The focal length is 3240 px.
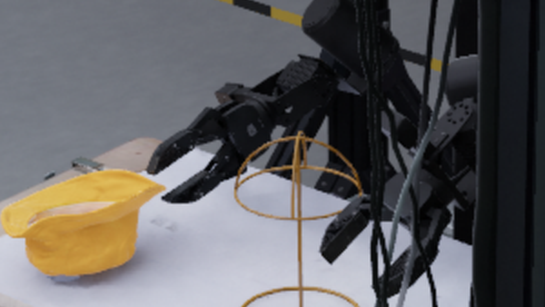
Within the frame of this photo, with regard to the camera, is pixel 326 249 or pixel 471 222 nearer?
pixel 326 249

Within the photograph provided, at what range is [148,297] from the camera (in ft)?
13.86

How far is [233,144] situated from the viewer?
4.37m

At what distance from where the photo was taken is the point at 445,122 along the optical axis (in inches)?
151.57

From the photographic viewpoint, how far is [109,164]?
465.4 centimetres

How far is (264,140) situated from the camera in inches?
171.96

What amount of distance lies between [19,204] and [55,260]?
124 mm

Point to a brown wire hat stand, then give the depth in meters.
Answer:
(295,171), 4.021 meters

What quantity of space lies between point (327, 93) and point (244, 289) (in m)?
0.31

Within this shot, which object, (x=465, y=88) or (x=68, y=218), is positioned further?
(x=68, y=218)

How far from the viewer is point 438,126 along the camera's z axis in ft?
12.64

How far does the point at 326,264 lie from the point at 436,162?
50.7cm

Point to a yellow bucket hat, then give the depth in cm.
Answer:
(73, 218), 419.0 cm

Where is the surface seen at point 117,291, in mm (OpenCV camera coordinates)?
(-203, 180, 4239)

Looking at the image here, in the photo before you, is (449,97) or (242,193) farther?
(242,193)

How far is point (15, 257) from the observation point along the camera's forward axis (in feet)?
14.23

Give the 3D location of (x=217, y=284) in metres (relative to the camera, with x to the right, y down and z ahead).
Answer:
(-0.073, 0.171, 4.254)

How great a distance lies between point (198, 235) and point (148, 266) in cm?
11.3

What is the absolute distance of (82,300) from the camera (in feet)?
13.83
